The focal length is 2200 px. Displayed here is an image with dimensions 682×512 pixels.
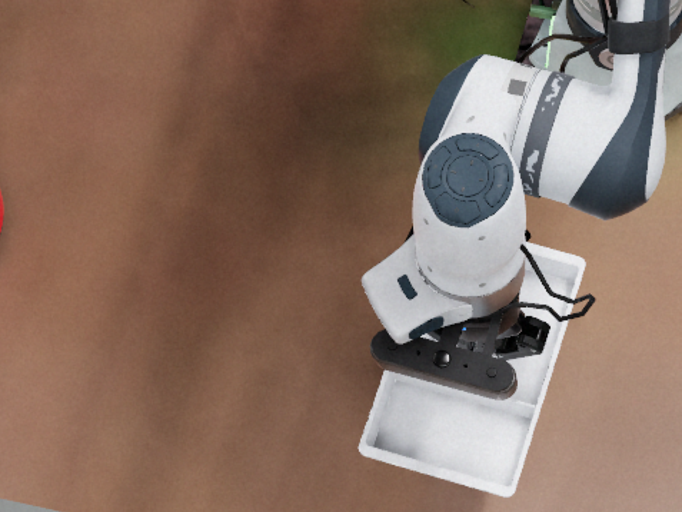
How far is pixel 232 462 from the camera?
2.10 metres

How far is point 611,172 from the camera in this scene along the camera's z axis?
5.478 feet

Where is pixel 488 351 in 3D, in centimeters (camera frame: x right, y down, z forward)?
(11.9, 7.7, 177.1)

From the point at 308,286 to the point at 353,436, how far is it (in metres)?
0.17

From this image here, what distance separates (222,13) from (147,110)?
139 millimetres

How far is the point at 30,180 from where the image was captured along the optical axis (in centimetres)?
225.3

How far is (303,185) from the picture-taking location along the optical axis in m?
2.24

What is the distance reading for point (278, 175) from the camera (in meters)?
2.25

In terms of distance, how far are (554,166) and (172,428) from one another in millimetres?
592

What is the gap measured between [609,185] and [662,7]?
0.458ft

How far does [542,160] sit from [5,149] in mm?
771

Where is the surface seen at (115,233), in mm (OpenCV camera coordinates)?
(-226, -22, 2221)

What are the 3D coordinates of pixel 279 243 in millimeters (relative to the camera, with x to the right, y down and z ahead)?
(-61, -12, 2208)

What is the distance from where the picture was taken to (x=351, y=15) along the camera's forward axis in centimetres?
233.1

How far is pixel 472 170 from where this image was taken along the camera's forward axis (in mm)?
1633

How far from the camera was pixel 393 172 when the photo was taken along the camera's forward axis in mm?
2241

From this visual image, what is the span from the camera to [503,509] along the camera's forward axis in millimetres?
2066
